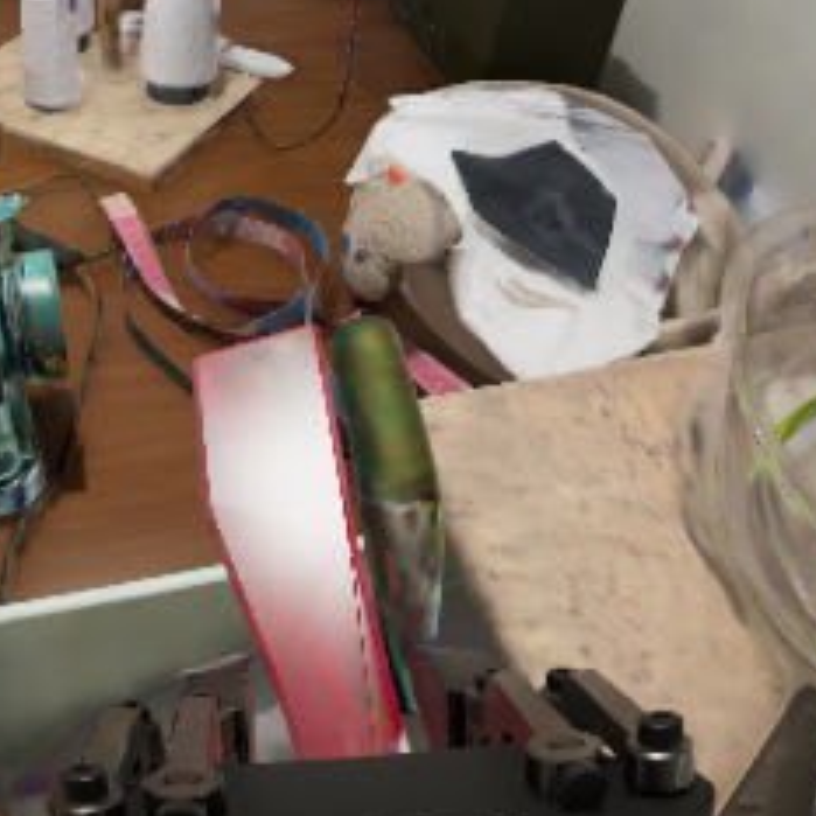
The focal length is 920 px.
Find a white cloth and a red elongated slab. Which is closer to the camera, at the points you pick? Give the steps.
White cloth: pixel (520, 337), depth: about 50.0 cm
Red elongated slab: pixel (299, 618), depth: about 22.7 cm
Compare the depths: 22.7 < 50.0
Closer to the camera: red elongated slab
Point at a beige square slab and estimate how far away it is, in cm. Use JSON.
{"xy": [155, 134], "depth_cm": 71.6}
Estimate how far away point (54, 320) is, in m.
0.441
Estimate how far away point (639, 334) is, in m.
0.492
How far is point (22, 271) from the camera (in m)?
0.445
